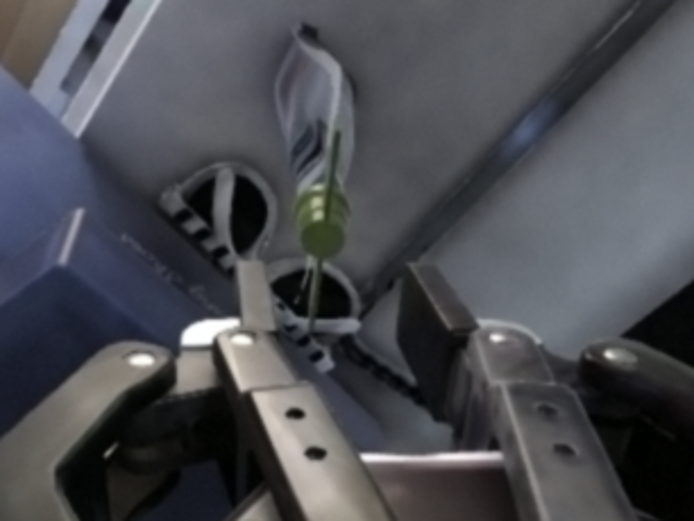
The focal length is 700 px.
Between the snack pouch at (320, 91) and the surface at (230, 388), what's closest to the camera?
The surface at (230, 388).

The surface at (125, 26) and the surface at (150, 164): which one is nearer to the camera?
The surface at (150, 164).

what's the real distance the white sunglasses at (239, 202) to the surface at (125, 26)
Roughly 20.2 cm.

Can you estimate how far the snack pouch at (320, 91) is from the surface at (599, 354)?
Roughly 13.2 cm.

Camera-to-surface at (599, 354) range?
Roughly 13.0 cm.

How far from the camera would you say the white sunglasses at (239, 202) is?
Roughly 32.8 cm.

